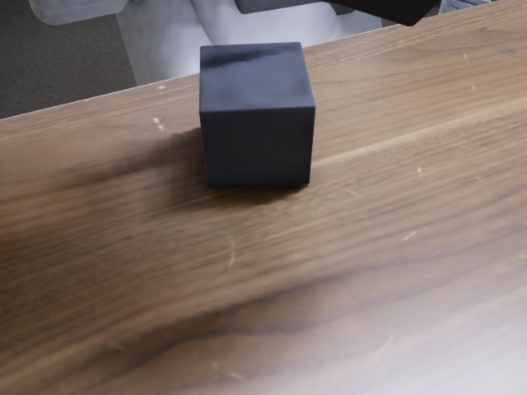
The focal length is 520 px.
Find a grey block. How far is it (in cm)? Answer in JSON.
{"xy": [254, 132], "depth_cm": 24.1}
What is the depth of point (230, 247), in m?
0.242
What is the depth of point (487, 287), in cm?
22.6
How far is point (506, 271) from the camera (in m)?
0.232
